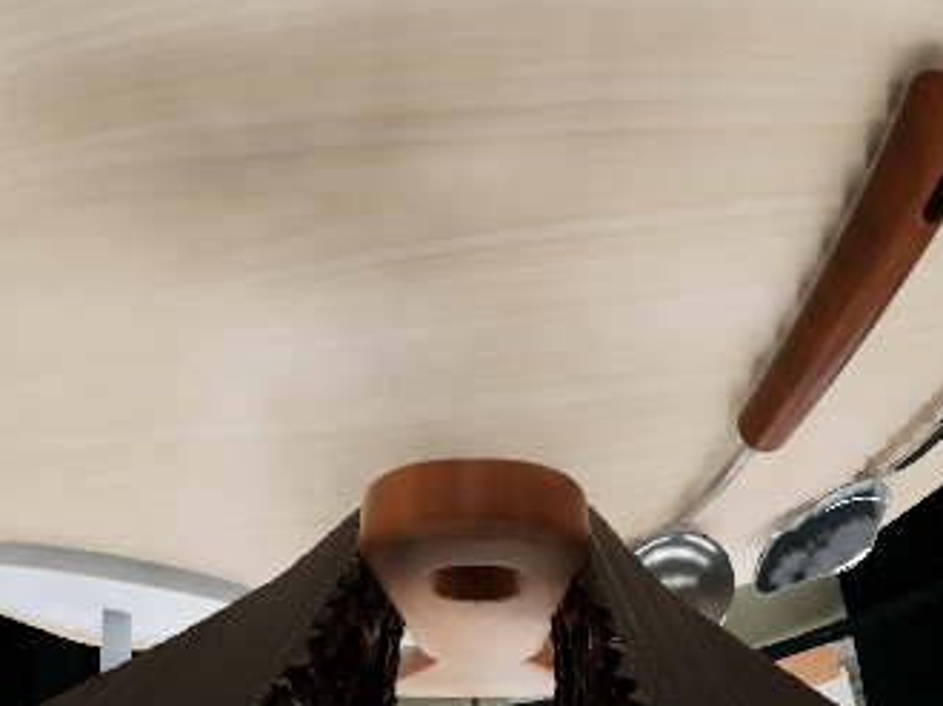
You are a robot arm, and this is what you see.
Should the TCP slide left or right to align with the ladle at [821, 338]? right
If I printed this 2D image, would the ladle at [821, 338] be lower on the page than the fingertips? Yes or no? No.
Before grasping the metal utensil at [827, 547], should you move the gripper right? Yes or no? Yes.
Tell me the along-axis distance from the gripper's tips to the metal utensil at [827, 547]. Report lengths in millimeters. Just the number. 182
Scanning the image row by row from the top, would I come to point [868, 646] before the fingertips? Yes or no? No.
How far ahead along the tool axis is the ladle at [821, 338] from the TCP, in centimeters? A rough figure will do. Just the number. 4
